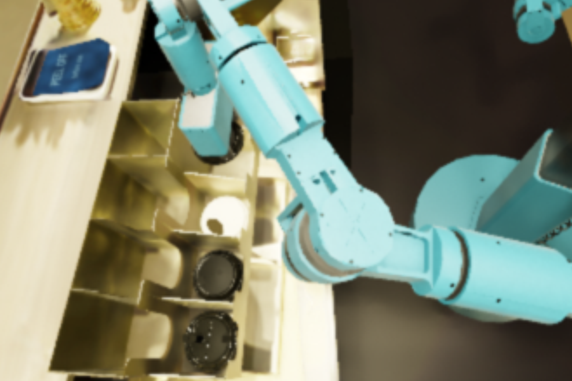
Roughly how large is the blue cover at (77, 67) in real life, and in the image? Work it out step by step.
True size ≈ 15.2 cm
Opposite edges: (38, 77), (107, 60)
Apparent size = √((107 − 38)² + (77 − 60)²) = 71 px
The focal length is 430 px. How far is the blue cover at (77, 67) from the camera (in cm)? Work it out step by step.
Distance from the camera = focal length × true size ÷ apparent size = 430 × 15.2 ÷ 71 = 92.1 cm
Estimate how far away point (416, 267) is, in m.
0.446
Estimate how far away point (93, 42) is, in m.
0.920
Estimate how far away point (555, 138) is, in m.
0.950
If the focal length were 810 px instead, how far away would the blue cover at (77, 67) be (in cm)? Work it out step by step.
Distance from the camera = focal length × true size ÷ apparent size = 810 × 15.2 ÷ 71 = 173.4 cm
